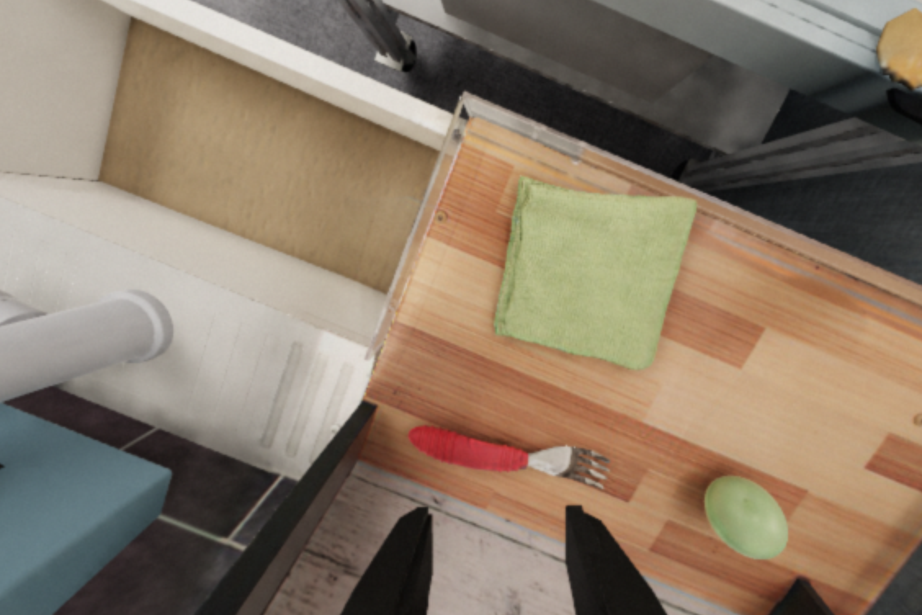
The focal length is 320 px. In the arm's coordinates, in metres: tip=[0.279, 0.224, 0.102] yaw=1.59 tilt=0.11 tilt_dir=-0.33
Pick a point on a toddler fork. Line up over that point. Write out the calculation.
Toddler fork: pixel (563, 460)
Spot straight below the gripper: (504, 393)
Error right in the picture ≈ 0.040 m
Error up in the picture ≈ -0.047 m
Picture right, in the arm's axes = (cos(yaw), sin(yaw)) = (cos(1.59), sin(1.59)) = (-0.019, 1.000)
Picture up, in the arm's axes = (-sin(yaw), cos(yaw)) = (-1.000, -0.019)
Move = error right × picture right + error up × picture up = 0.040 × (-0.019, 1.000) + (-0.047) × (-1.000, -0.019) = (0.046, 0.041) m
Goal = tip + move = (0.279, 0.224) + (0.046, 0.041) = (0.325, 0.265) m
Distance to move = √(0.046² + 0.041²) = 0.062 m
Lined up before the move (within 0.02 m)? 0.062 ≥ 0.02, so no
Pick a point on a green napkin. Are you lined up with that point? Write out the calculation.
Green napkin: pixel (556, 287)
Spot straight below the gripper: (504, 393)
Error right in the picture ≈ 0.031 m
Error up in the picture ≈ 0.075 m
Picture right, in the arm's axes = (cos(yaw), sin(yaw)) = (cos(1.59), sin(1.59)) = (-0.019, 1.000)
Picture up, in the arm's axes = (-sin(yaw), cos(yaw)) = (-1.000, -0.019)
Move = error right × picture right + error up × picture up = 0.031 × (-0.019, 1.000) + 0.075 × (-1.000, -0.019) = (-0.076, 0.030) m
Goal = tip + move = (0.279, 0.224) + (-0.076, 0.030) = (0.203, 0.254) m
Distance to move = √((-0.076)² + 0.030²) = 0.082 m
Lined up (within 0.02 m)? 0.082 ≥ 0.02, so no
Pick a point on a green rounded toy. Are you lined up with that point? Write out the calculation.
Green rounded toy: pixel (742, 525)
Spot straight below the gripper: (504, 393)
Error right in the picture ≈ 0.138 m
Error up in the picture ≈ -0.059 m
Picture right, in the arm's axes = (cos(yaw), sin(yaw)) = (cos(1.59), sin(1.59)) = (-0.019, 1.000)
Picture up, in the arm's axes = (-sin(yaw), cos(yaw)) = (-1.000, -0.019)
Move = error right × picture right + error up × picture up = 0.138 × (-0.019, 1.000) + (-0.059) × (-1.000, -0.019) = (0.056, 0.139) m
Goal = tip + move = (0.279, 0.224) + (0.056, 0.139) = (0.335, 0.363) m
Distance to move = √(0.056² + 0.139²) = 0.150 m
Lined up (within 0.02 m)? 0.150 ≥ 0.02, so no
